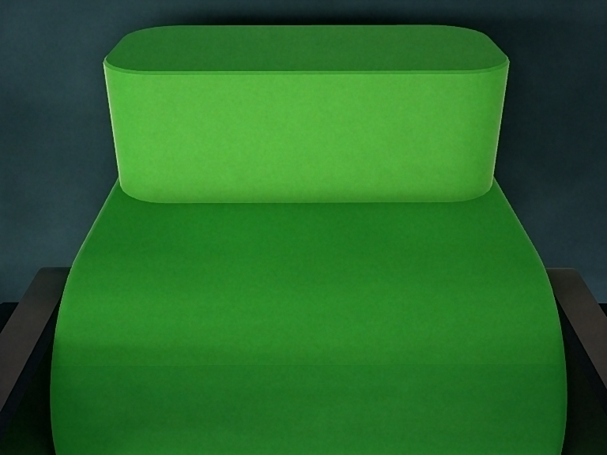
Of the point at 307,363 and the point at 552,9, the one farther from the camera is the point at 552,9.
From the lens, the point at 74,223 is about 14.9 centimetres away.
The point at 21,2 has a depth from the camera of 12.7 centimetres.
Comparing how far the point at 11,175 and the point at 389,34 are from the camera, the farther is the point at 11,175.
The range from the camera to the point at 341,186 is 10.6 centimetres.
